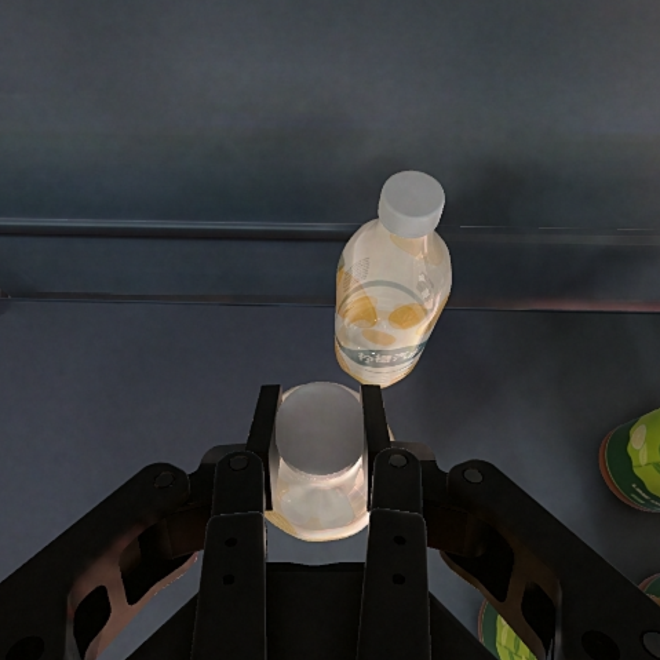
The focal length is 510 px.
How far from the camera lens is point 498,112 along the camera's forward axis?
25.1 cm

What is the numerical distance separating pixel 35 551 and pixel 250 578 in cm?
34.5

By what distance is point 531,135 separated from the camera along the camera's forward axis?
26.5 cm

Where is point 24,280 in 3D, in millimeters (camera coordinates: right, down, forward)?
(-261, -43, 431)

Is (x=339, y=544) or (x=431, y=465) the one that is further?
(x=339, y=544)

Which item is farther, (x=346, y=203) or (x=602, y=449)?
(x=602, y=449)

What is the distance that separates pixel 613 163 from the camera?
28.3cm

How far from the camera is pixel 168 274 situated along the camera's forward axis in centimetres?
41.7

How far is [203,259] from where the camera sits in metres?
0.39

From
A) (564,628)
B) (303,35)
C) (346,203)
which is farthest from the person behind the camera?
(346,203)

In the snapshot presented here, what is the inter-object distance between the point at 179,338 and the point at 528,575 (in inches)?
14.21

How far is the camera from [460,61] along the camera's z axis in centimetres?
22.4

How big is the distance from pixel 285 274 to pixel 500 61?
23.3 cm

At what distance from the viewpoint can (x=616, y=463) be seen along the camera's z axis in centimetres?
35.6

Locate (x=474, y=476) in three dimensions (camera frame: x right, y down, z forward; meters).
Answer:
(0.036, 0.036, 0.126)

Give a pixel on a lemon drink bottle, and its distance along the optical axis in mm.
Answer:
(392,263), 258 mm

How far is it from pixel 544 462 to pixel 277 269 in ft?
0.83

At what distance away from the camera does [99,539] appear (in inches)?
4.32
